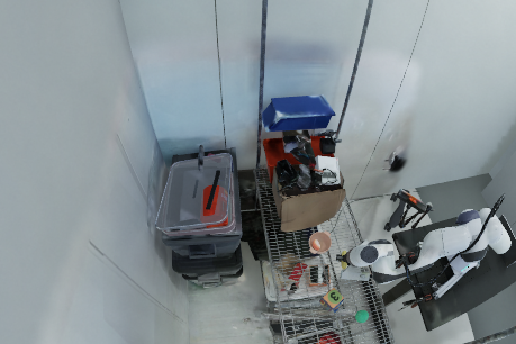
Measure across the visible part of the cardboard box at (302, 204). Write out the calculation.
Actual size ~ 36.2 cm
Edges: (274, 197), (335, 214)
Size in the image = sqrt((335 - 274)**2 + (214 - 197)**2) = 63 px
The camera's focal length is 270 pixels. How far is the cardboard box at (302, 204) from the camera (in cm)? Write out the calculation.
Distance = focal length * actual size / size in the image = 270 * 36.2 / 63 = 155.1 cm
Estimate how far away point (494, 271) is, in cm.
124.1
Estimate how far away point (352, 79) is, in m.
1.310
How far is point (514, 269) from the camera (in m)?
1.232
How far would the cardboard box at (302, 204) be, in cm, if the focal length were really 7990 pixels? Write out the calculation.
Distance = focal length * actual size / size in the image = 7990 * 36.2 / 63 = 4591.1 cm
